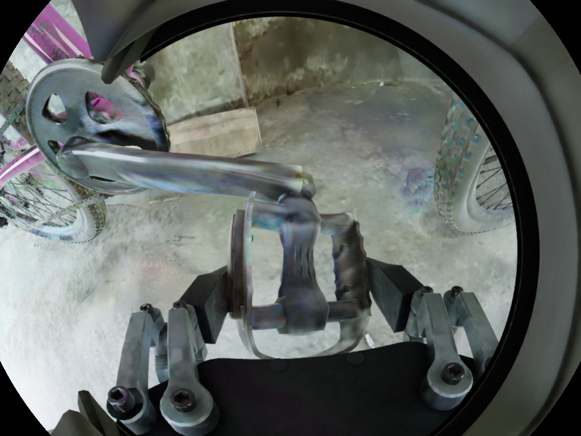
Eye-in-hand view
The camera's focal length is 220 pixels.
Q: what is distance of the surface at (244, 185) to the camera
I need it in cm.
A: ~13 cm.
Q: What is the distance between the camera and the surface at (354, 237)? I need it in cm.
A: ~13 cm.
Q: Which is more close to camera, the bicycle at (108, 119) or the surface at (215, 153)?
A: The bicycle at (108, 119).
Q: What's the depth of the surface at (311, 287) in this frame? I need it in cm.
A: ~11 cm.
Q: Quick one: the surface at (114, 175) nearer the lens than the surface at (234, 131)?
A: Yes.
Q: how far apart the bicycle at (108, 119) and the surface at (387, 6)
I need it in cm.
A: ~19 cm.
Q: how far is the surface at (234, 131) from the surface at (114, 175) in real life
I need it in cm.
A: ~31 cm.
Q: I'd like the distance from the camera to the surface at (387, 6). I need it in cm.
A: ~1 cm.
